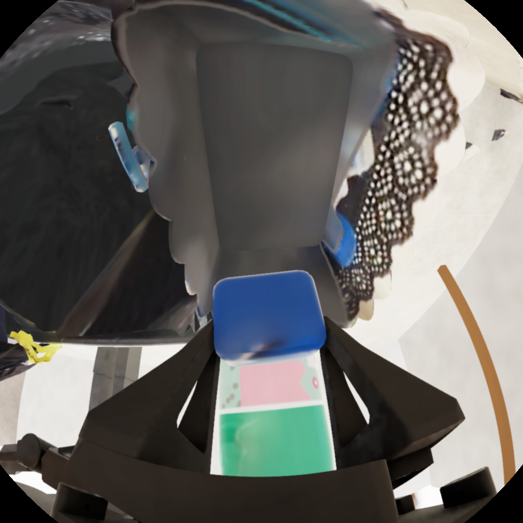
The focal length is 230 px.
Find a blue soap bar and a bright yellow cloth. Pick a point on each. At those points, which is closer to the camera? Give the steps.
Blue soap bar: at (253, 324), depth ≈ 9.4 cm
Bright yellow cloth: at (32, 356), depth ≈ 24.0 cm
Compare the depths: 9.4 < 24.0
Answer: blue soap bar
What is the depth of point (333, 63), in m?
0.09
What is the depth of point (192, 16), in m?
0.04
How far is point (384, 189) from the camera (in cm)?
10.4
